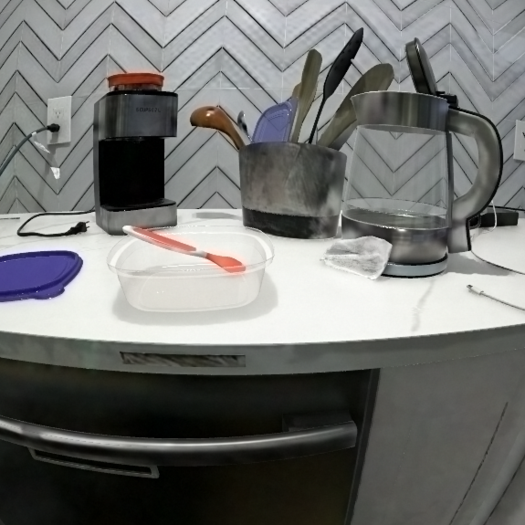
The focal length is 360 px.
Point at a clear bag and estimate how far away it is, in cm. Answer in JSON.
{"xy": [362, 252], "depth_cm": 45.2}
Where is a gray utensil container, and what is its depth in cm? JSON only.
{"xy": [311, 196], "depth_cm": 57.1}
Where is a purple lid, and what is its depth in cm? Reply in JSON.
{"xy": [27, 278], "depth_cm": 34.0}
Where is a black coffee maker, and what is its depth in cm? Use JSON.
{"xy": [131, 163], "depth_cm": 65.3}
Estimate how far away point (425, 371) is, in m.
0.328
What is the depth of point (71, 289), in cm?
33.8
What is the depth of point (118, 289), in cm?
35.2
